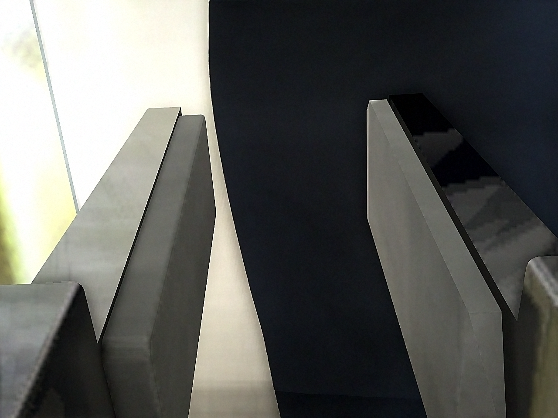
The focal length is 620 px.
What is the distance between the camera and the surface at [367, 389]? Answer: 10.2 cm or so.
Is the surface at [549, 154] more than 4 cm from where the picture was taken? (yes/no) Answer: yes
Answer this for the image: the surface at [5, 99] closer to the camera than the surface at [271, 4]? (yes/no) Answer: no
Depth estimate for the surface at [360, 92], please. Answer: Depth: 9.2 cm.
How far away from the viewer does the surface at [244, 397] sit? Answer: That's 12.4 cm.
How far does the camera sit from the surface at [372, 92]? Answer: The surface at [372, 92] sits about 9.1 cm away.
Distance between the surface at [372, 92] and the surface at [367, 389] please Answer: Around 4.8 cm.
